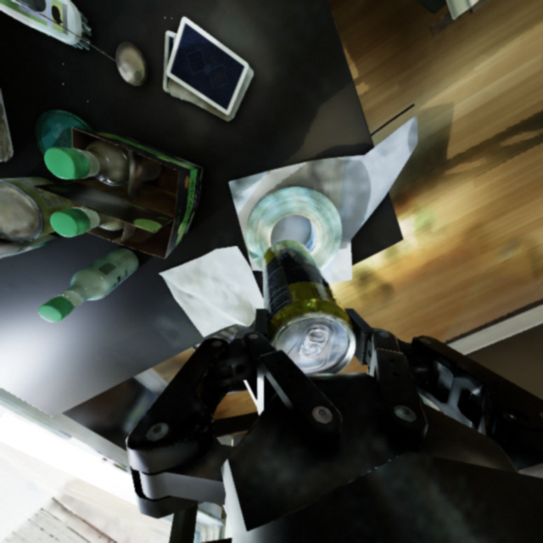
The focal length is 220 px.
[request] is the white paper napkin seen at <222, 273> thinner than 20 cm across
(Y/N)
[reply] Y
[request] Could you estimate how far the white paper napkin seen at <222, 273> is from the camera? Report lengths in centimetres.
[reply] Estimated at 42.7 cm.
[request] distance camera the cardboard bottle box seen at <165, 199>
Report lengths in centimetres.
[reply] Roughly 32.0 cm.
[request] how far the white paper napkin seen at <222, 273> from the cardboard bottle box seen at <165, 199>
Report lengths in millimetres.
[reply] About 162 mm apart.
